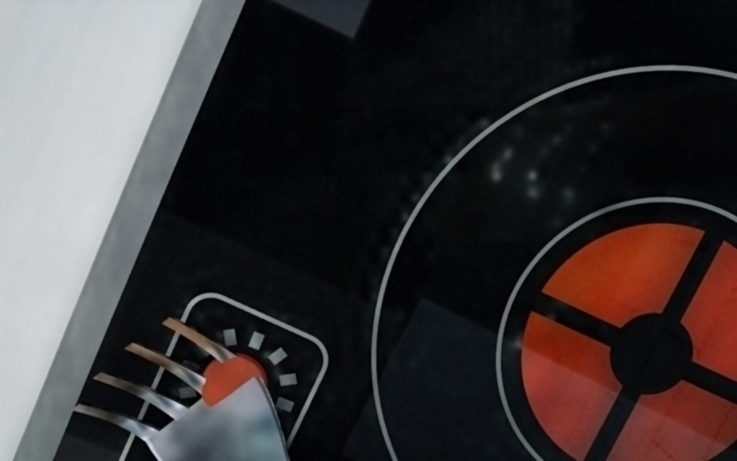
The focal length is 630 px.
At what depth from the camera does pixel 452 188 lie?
0.118 meters

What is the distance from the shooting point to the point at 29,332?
124 mm

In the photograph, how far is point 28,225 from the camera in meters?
0.121

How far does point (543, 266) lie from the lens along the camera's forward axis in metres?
0.120

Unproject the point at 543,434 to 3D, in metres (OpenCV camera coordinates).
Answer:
(0.034, 0.040, 0.124)

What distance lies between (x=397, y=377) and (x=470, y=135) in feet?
0.157

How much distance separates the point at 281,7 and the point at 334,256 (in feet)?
0.150

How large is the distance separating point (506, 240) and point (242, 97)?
0.055 m

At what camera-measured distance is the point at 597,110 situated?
0.116m

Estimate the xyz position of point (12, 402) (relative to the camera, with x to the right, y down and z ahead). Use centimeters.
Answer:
(-7.1, 3.4, 12.5)

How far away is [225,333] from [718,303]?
0.095 meters

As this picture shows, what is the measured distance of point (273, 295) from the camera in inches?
4.71

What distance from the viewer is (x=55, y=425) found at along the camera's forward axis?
0.122 m

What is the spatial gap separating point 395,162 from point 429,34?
24 mm

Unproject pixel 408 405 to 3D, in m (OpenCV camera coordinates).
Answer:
(0.008, 0.034, 0.123)

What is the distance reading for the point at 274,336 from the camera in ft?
0.396

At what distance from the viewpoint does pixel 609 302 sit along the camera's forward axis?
0.397 ft
